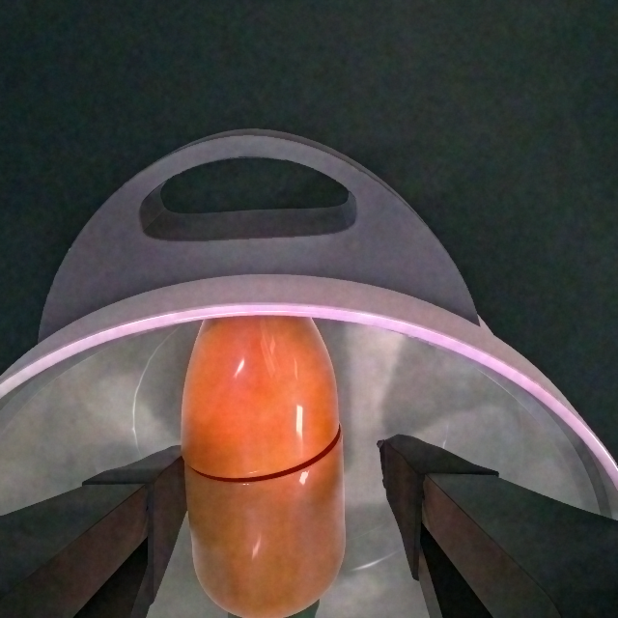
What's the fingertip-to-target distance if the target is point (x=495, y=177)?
~77 mm
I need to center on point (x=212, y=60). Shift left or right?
left
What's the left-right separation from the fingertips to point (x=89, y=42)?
left: 37 mm
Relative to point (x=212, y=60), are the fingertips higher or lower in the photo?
lower
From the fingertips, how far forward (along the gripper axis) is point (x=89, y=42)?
~7 mm
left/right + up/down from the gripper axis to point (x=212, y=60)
left: 14 mm and up: 85 mm
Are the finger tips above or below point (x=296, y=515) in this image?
above
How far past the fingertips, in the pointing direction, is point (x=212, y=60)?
~7 mm
